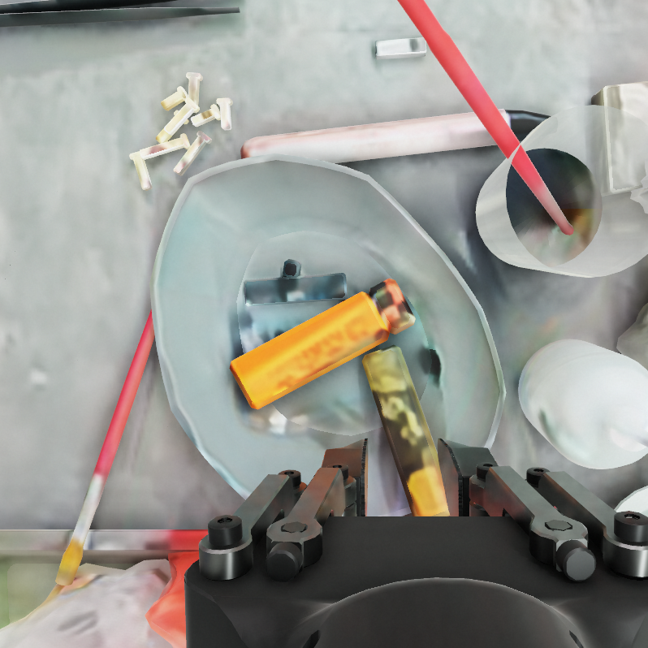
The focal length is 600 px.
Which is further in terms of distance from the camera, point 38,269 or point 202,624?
point 38,269

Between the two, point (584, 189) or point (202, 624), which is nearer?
point (202, 624)

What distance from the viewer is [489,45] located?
260mm

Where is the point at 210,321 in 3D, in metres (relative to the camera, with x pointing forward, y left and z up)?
(0.274, 0.050, 0.001)

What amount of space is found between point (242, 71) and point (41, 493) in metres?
0.218

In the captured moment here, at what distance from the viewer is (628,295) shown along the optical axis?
0.871 ft

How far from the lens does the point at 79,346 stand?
290 mm

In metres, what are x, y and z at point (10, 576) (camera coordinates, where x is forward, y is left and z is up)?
(0.302, 0.147, -0.120)

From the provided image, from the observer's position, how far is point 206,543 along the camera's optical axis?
0.381ft

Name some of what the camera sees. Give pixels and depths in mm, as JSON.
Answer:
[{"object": "squeeze bottle", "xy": [594, 389], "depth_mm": 214}, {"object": "orange lighter", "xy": [314, 351], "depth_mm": 264}, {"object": "clear cup", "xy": [541, 198], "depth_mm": 226}]

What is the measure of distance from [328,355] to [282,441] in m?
0.047

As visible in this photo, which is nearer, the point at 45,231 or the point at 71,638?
the point at 71,638

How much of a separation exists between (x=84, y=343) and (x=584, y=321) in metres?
0.231

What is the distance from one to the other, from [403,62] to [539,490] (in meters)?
0.197

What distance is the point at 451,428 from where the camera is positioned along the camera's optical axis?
265 millimetres

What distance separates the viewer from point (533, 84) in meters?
0.260

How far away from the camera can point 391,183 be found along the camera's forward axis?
0.269 m

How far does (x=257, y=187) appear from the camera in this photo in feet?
0.848
